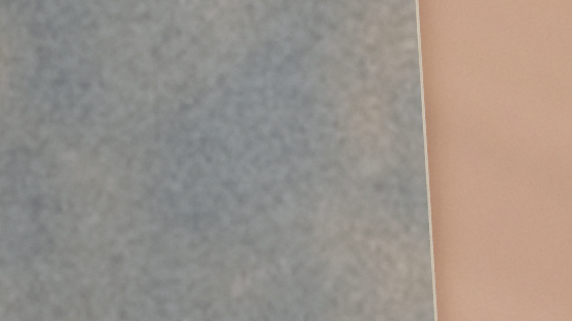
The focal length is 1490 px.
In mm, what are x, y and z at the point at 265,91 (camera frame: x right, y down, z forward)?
(-2, -8, 181)

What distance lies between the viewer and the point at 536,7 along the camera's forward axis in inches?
7.30

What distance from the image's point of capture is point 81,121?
0.179 m

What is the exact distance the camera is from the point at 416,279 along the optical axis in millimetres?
178

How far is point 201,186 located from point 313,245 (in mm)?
15

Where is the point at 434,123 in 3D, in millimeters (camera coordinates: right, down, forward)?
(18, -5, 184)

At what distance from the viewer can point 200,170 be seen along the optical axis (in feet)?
0.587

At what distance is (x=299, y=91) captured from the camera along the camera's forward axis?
181mm

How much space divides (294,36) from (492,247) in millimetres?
35

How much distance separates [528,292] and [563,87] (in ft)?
0.084

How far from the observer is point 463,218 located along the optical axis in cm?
18.3

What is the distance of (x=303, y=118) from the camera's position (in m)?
0.180

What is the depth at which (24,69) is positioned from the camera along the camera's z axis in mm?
179

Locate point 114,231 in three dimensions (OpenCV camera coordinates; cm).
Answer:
(-2.0, 0.8, 17.8)

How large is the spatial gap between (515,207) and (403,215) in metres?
0.015

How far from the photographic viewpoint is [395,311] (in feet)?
0.584
